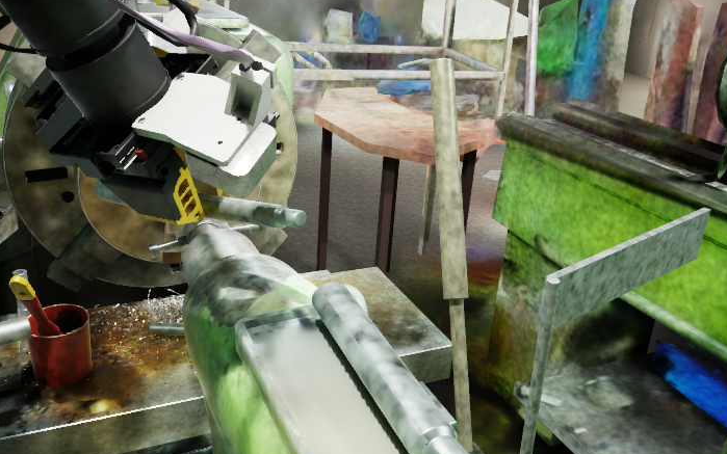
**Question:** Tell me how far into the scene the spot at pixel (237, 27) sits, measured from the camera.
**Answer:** roughly 111.2 cm

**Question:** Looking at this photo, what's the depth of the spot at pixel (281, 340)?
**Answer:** roughly 41.9 cm

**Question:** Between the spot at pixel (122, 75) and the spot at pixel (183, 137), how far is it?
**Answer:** roughly 5.2 cm

